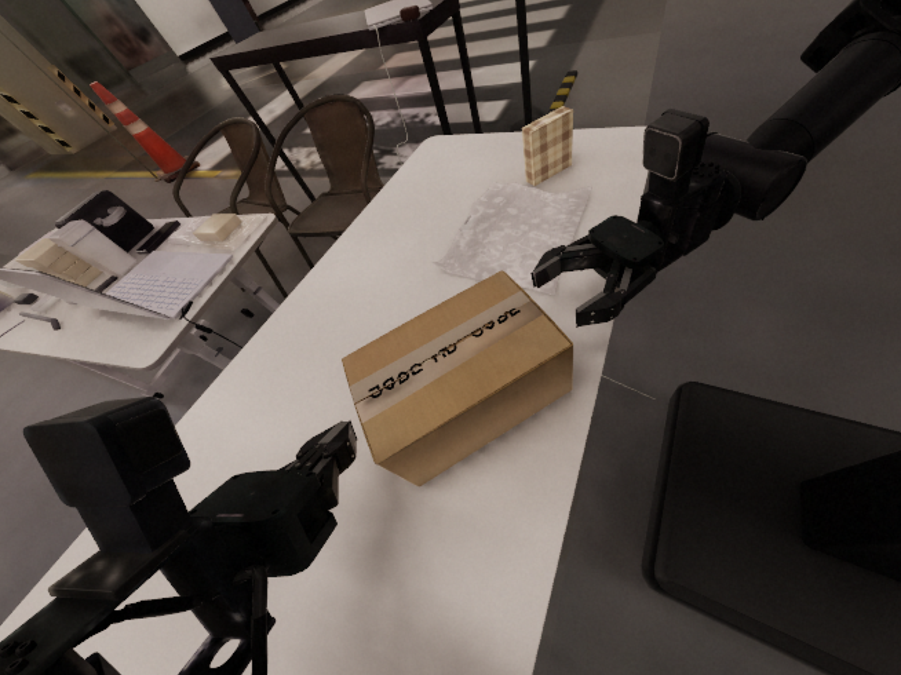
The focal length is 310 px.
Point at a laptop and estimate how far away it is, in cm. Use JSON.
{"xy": [142, 291], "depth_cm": 91.6}
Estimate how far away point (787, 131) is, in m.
0.371
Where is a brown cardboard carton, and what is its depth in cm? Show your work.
Location: (437, 382)
Edge pixels: (363, 432), (554, 322)
Apparent size = √((554 - 363)² + (432 - 322)²) = 220 px
Real size ≈ 22.0 cm
Distance from the camera = focal length × real size / apparent size = 310 × 22.0 / 220 = 31.0 cm
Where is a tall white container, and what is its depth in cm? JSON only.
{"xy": [70, 237], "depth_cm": 90.5}
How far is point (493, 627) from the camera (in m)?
0.286
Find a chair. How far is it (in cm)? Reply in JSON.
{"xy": [346, 113], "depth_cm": 147.3}
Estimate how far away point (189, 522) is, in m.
0.174
